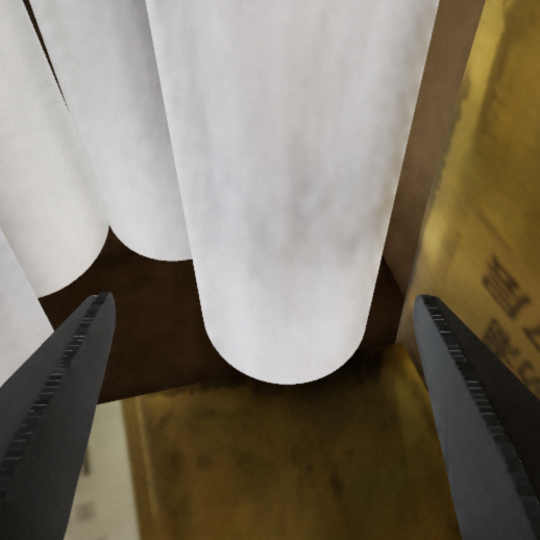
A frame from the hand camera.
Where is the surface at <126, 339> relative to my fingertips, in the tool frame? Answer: The gripper should go 4.9cm to the left, 7.6cm down and 6.7cm forward.
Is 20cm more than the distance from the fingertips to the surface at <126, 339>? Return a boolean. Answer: True
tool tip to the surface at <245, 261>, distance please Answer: 0.9cm in a straight line.
